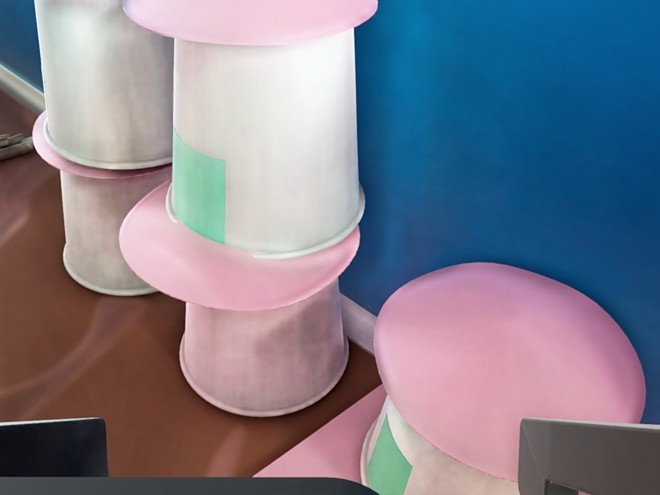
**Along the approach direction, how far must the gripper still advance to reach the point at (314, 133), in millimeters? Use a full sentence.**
The along-axis distance from the fingertips to the point at (314, 133) works out to 73 millimeters.

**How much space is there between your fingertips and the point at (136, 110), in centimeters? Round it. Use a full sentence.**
The gap from the gripper tips to the point at (136, 110) is around 16 centimeters.

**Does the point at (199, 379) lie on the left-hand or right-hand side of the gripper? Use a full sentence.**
For alignment with the point at (199, 379), the direction of travel is left.

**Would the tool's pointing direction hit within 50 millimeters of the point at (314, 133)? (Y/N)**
N.

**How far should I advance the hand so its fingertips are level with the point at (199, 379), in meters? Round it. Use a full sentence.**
The forward distance from the fingertips along the gripper's axis to the point at (199, 379) is 0.12 meters.

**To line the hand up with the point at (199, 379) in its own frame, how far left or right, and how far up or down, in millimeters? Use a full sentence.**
To center the point at (199, 379) on the tool axis, the gripper moves 48 millimeters to the left and 30 millimeters down.

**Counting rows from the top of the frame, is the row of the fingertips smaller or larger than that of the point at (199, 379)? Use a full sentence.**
The row number is larger for the fingertips.

